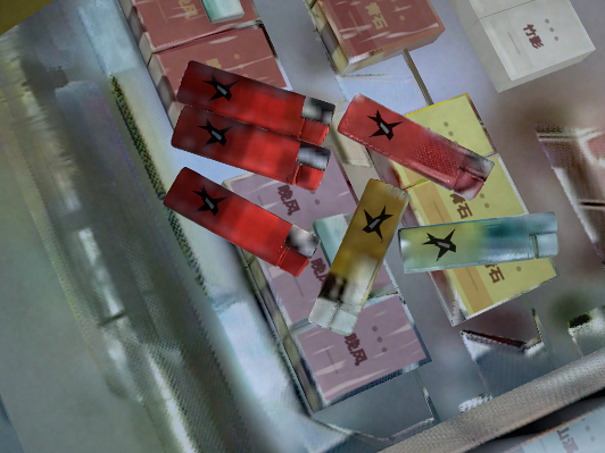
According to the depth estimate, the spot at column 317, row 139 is 58.6 cm from the camera.
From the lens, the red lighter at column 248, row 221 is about 57.9 cm away.
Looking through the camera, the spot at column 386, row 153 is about 58.6 cm away.
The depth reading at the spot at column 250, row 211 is 58.0 cm.
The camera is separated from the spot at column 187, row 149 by 58.8 cm.
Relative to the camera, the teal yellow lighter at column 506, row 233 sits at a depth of 57.6 cm.
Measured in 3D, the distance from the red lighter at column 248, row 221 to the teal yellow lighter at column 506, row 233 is 13.1 cm.
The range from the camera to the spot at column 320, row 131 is 58.7 cm.
